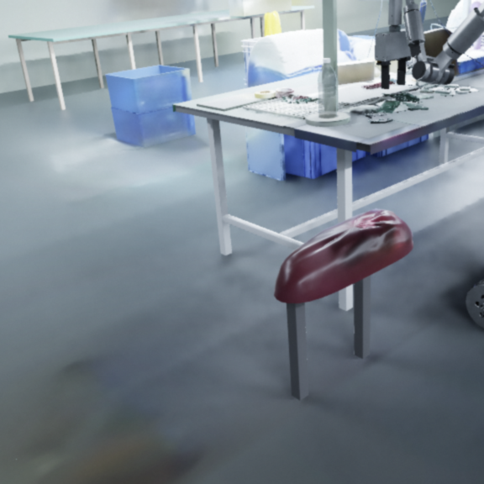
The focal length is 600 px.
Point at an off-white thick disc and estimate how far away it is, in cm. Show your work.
Location: (339, 119)
Opposite edges: (305, 120), (351, 118)
Span in pixels = √((351 − 305)² + (120 − 118)²) = 46 px
Actual span ≈ 15.6 cm
Depth = focal length × actual span ÷ span in pixels = 600 × 15.6 ÷ 46 = 203.5 cm
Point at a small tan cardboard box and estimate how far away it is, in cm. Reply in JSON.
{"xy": [356, 71], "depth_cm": 260.9}
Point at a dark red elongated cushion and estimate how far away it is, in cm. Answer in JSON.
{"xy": [344, 266], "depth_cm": 165.8}
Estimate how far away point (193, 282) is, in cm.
265.3
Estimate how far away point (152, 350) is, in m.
2.191
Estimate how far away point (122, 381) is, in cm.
203.7
